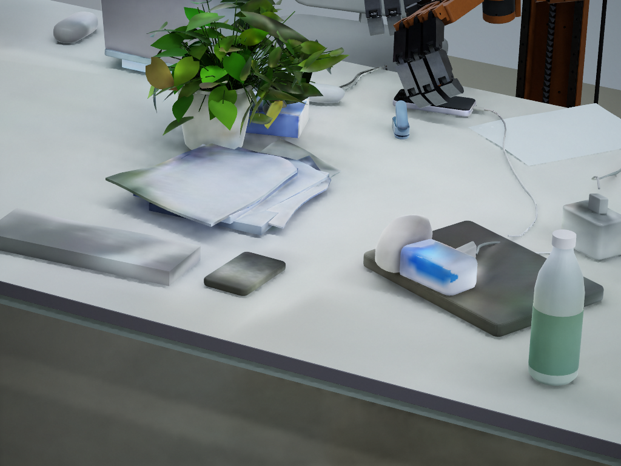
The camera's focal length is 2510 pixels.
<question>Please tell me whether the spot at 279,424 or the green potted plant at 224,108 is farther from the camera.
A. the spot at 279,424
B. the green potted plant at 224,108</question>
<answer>A.</answer>
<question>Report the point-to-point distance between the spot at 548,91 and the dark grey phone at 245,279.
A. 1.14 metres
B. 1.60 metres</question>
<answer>B.</answer>
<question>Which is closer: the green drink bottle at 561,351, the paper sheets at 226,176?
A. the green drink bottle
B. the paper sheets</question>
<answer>A.</answer>
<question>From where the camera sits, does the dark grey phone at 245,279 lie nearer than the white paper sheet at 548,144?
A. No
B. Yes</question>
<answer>B.</answer>
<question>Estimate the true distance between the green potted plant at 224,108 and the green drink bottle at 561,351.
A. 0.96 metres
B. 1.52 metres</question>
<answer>A.</answer>
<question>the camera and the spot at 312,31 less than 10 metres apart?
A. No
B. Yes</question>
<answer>B.</answer>
